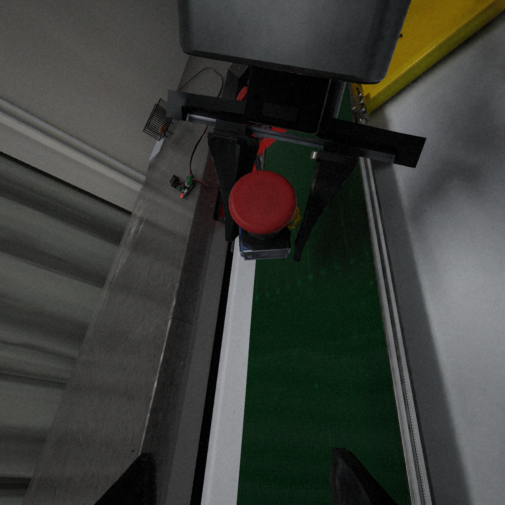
What is the vertical displacement of the red button at <263, 211> from the gripper axis in the tool frame?
9.2 cm up
Measure the sideways offset of the conveyor at <405, 399> from the jaws.
9.6 cm to the right
Which is in closer range of the fingertips, the spot at <494, 275> or the spot at <238, 12>?
the spot at <238, 12>
Give the horizontal offset in the image from the fingertips to the red button at <263, 211>.
0.7 cm to the right
